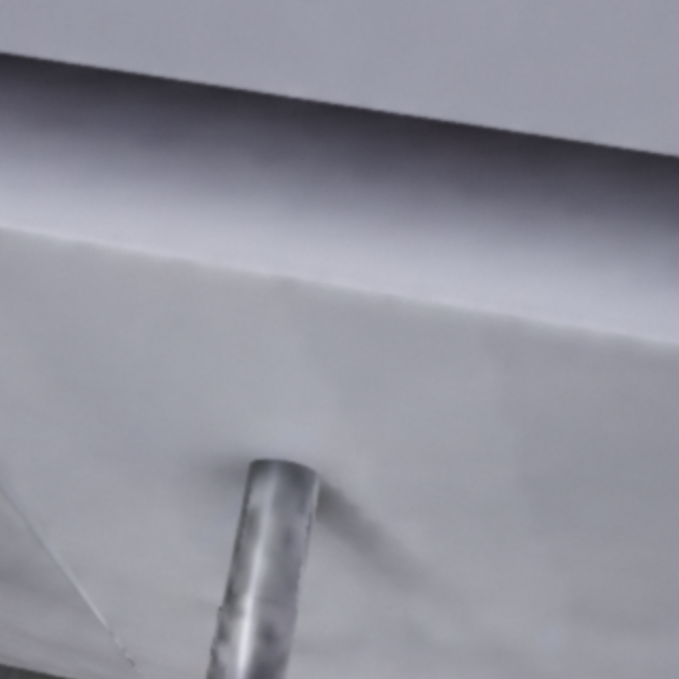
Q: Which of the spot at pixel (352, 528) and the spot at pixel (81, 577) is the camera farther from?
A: the spot at pixel (81, 577)
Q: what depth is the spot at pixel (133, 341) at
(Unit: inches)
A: approximately 2.7 in
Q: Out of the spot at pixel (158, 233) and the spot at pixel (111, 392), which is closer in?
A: the spot at pixel (158, 233)
